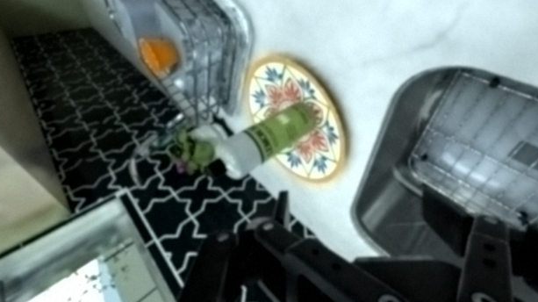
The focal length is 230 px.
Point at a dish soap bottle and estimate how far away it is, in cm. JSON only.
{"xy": [261, 136], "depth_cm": 34.9}
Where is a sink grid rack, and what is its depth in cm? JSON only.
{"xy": [494, 82], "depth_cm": 41.7}
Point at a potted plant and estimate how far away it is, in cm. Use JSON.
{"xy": [200, 144], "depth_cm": 64.8}
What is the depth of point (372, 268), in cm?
8.2
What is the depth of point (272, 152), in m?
0.361
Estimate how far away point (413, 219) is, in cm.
55.1
